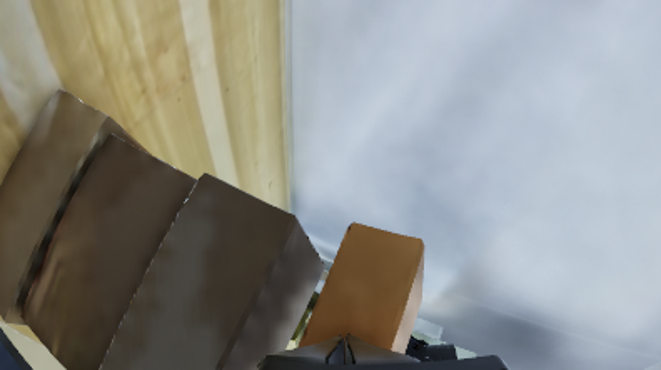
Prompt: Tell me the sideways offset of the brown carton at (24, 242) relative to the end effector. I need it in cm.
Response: 23.1 centimeters left.

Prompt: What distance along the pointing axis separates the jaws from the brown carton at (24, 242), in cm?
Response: 3.0 centimeters.

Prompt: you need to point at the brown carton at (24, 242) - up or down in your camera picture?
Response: Up.

